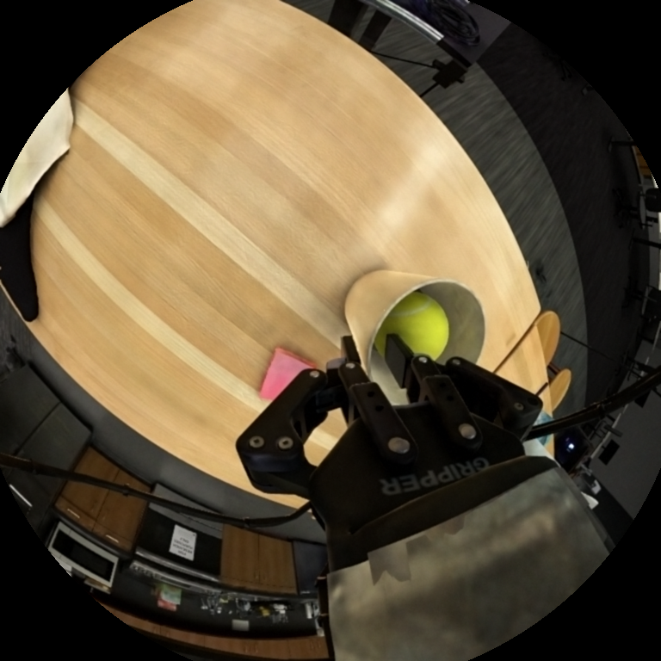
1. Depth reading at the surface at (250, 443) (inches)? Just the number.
3.0
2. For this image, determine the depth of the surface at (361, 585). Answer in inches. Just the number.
1.1
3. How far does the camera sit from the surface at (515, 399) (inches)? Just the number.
3.4
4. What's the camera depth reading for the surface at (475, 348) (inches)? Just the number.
6.8
